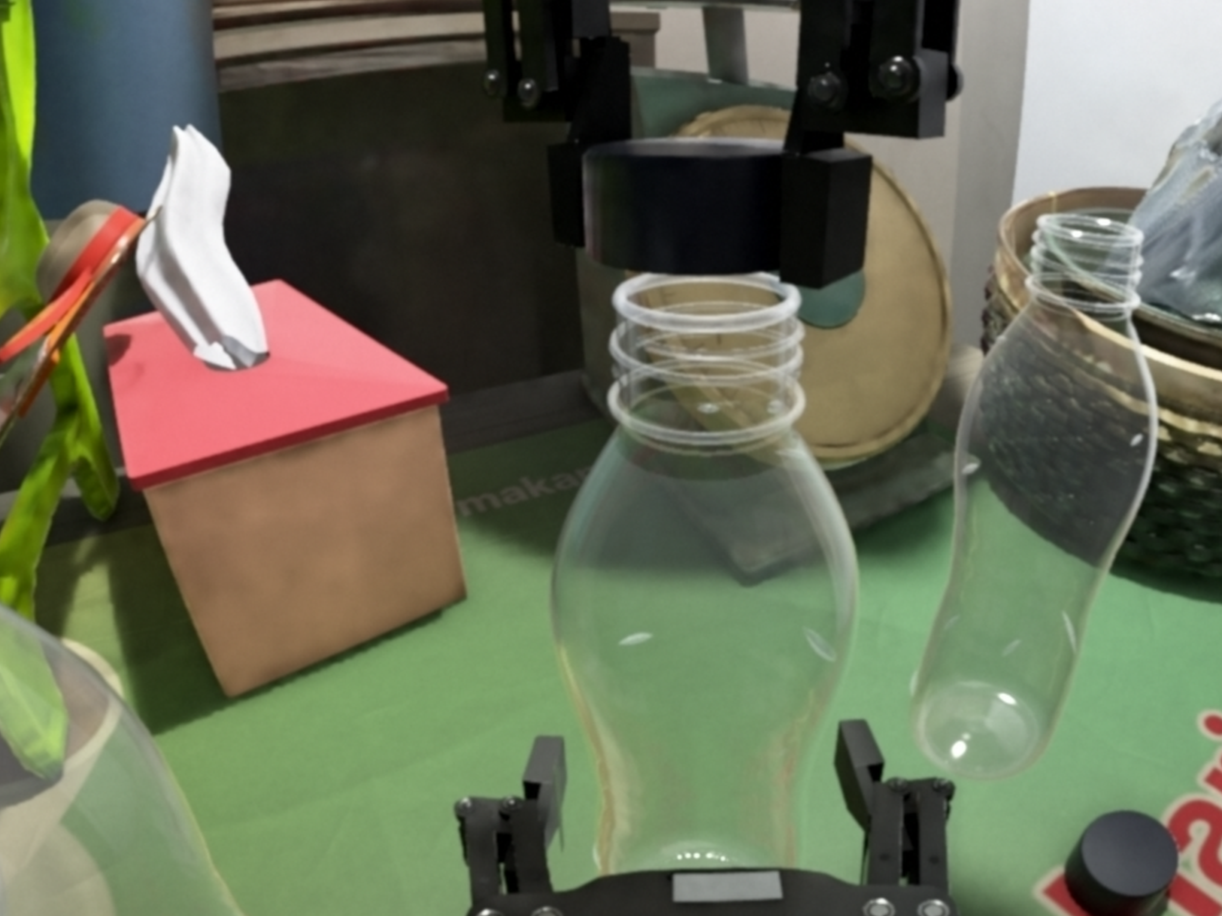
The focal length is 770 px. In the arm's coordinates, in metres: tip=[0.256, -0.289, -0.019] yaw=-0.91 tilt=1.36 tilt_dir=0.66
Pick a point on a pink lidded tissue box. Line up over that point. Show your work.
Pink lidded tissue box: pixel (315, 539)
Where the gripper would land: (697, 897)
Error right in the picture ≈ -0.163 m
Error up in the picture ≈ 0.126 m
Picture right, in the arm's axes = (cos(yaw), sin(yaw)) = (cos(-0.91), sin(-0.91)) = (0.614, -0.790)
Picture up, in the arm's axes = (-sin(yaw), cos(yaw)) = (0.790, 0.614)
Move = error right · picture right + error up · picture up = -0.163 · (0.614, -0.790) + 0.126 · (0.790, 0.614) = (-0.001, 0.206) m
Goal = tip + move = (0.256, -0.289) + (-0.001, 0.206) = (0.255, -0.083) m
Distance to move = √((-0.001)² + 0.206²) = 0.206 m
Lined up before the move (within 0.02 m)? 0.206 ≥ 0.02, so no
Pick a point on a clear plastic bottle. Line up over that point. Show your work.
Clear plastic bottle: pixel (1040, 385)
Where the gripper would land: (697, 897)
Error right in the picture ≈ 0.099 m
Error up in the picture ≈ 0.054 m
Picture right, in the arm's axes = (cos(yaw), sin(yaw)) = (cos(-0.91), sin(-0.91)) = (0.614, -0.790)
Picture up, in the arm's axes = (-sin(yaw), cos(yaw)) = (0.790, 0.614)
Move = error right · picture right + error up · picture up = 0.099 · (0.614, -0.790) + 0.054 · (0.790, 0.614) = (0.103, -0.045) m
Goal = tip + move = (0.256, -0.289) + (0.103, -0.045) = (0.359, -0.334) m
Distance to move = √(0.103² + (-0.045)²) = 0.112 m
Lined up before the move (within 0.02 m)? 0.112 ≥ 0.02, so no
